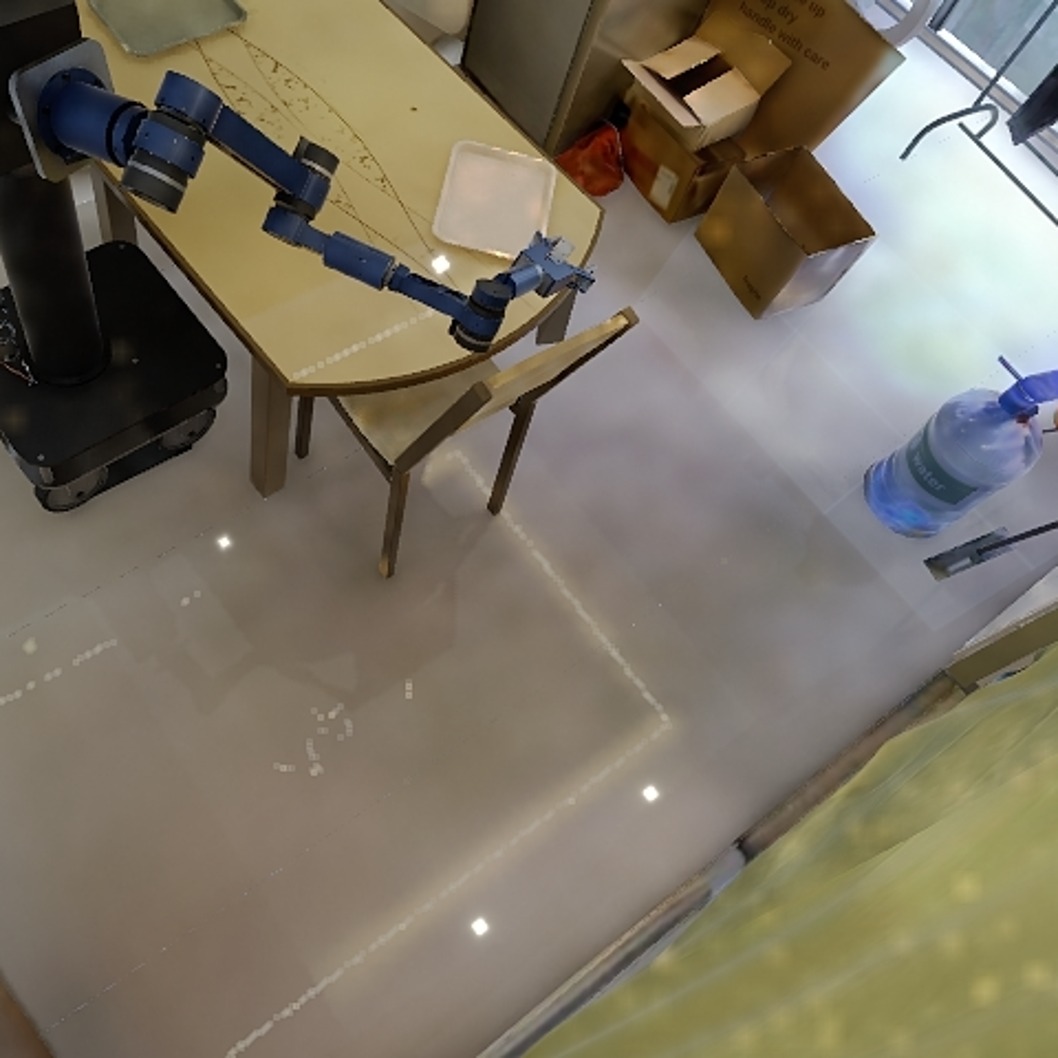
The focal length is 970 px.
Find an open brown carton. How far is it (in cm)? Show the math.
Location: (812, 239)
Opposite edges: (730, 170), (828, 292)
Span in the image = √((828 − 730)² + (292 − 170)²) = 156 px
Physical span ≈ 50.3 cm
Depth = focal length × physical span / span in the image = 970 × 50.3 / 156 = 312.8 cm
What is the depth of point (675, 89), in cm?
298.7
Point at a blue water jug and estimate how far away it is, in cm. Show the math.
Location: (957, 439)
Opposite edges: (943, 403), (1010, 482)
Span in the image = √((1010 − 943)² + (482 − 403)²) = 104 px
Physical span ≈ 25.7 cm
Depth = focal length × physical span / span in the image = 970 × 25.7 / 104 = 239.7 cm
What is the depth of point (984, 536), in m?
2.804
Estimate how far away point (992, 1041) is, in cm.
64.2
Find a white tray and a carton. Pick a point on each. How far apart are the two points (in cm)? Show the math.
White tray: at (486, 208), depth ≈ 204.9 cm
Carton: at (677, 82), depth ≈ 299.8 cm
Difference across the image ≈ 98.1 cm
Depth difference = 299.8 − 204.9 = 94.9 cm
Total distance = √(difference across the image² + depth difference²) = √(98.1² + 94.9²) = 136.5 cm
